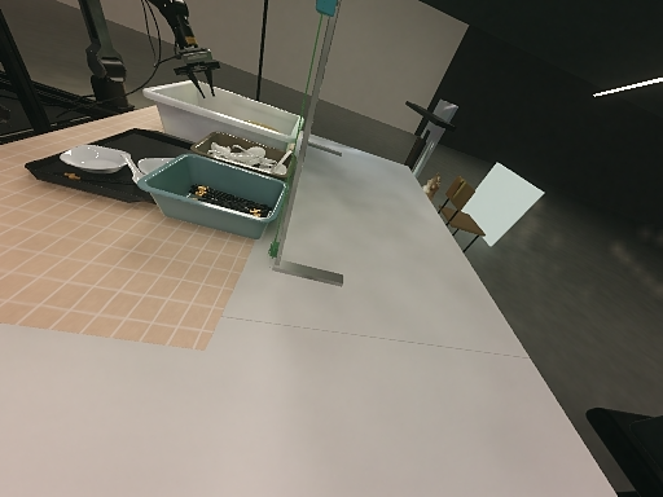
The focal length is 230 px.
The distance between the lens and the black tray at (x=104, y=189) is fifty-three centimetres.
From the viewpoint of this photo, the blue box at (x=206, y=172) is sixty-six centimetres away.
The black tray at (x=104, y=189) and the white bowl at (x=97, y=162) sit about seventeen centimetres from each other.
